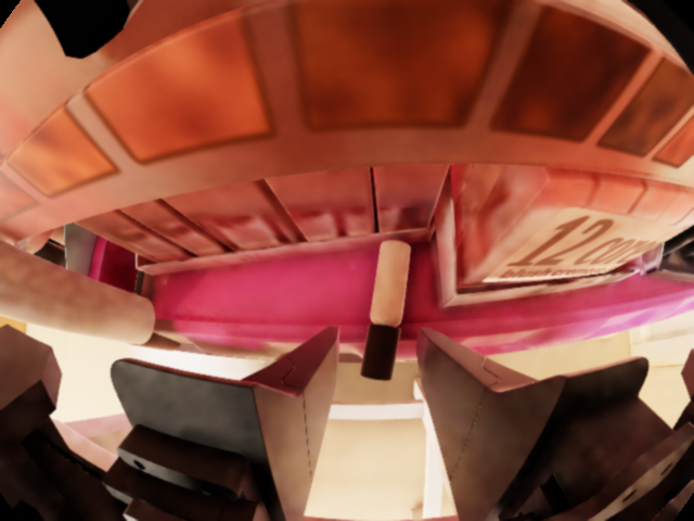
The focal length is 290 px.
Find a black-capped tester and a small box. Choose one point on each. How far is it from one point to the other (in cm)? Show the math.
Black-capped tester: at (385, 310), depth ≈ 12.1 cm
Small box: at (511, 234), depth ≈ 7.0 cm
Gap in the image plane ≈ 4.1 cm
Depth gap = 12.1 − 7.0 = 5.1 cm
Straight-line distance = √(gap in the image plane² + depth gap²) = √(4.1² + 5.1²) = 6.5 cm
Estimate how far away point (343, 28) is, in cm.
2.4
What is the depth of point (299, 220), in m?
0.12
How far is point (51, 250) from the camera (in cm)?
16.5
